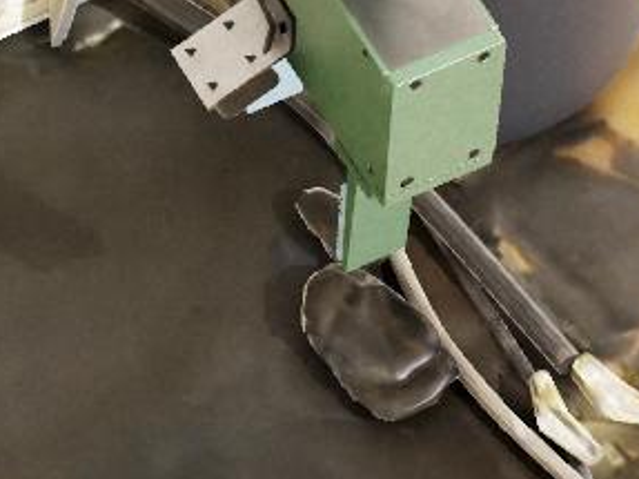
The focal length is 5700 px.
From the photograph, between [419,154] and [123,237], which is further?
[123,237]

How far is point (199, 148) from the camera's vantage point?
218.2 cm

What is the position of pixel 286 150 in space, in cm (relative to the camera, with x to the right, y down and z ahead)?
(-1.3, -3.4, 217.9)

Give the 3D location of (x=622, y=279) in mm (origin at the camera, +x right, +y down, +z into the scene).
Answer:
(114, 15, 2136)

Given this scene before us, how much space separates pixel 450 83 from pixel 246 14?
102mm

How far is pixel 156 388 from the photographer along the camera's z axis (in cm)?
212.2

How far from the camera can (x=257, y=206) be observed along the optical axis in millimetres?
2166

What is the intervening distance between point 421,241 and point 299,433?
0.095 meters

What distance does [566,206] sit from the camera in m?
2.157

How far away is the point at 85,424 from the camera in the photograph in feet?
6.940

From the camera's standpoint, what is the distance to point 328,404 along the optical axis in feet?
6.934

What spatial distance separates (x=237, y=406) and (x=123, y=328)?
5.6cm

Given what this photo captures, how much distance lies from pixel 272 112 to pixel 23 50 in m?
0.103

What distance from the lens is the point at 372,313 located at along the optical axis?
6.928 feet

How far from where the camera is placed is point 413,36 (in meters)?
1.866

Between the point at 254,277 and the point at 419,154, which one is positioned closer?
the point at 419,154

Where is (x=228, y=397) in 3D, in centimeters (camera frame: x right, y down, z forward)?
(-3.4, 5.9, 211.8)

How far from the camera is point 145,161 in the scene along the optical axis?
7.154ft

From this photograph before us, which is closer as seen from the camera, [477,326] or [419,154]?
[419,154]

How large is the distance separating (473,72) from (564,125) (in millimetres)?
309

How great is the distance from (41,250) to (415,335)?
0.155 m
